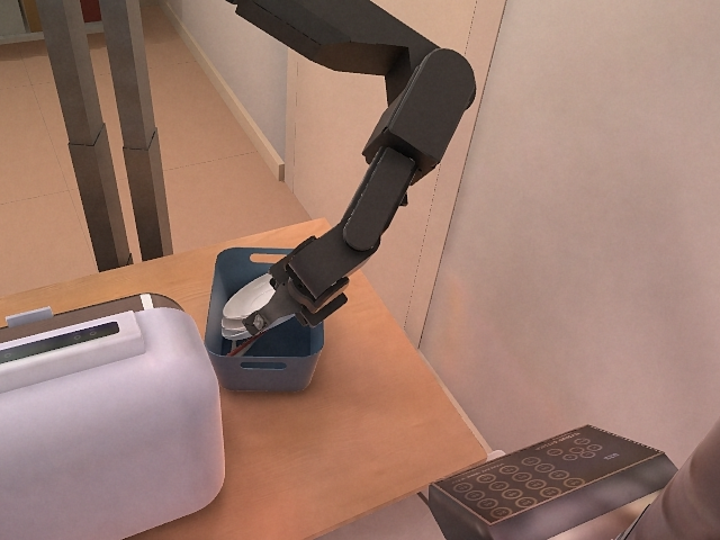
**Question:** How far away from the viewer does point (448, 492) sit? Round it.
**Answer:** Around 71 cm

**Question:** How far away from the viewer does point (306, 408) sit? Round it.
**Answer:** Around 107 cm

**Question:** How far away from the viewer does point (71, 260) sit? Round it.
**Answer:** Around 228 cm

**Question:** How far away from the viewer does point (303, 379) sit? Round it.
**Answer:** Around 106 cm

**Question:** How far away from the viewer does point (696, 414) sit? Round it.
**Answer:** Around 117 cm

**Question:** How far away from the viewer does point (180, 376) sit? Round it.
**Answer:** Around 76 cm

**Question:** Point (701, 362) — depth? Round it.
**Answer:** Around 113 cm

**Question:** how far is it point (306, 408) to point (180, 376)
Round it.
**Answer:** Around 35 cm

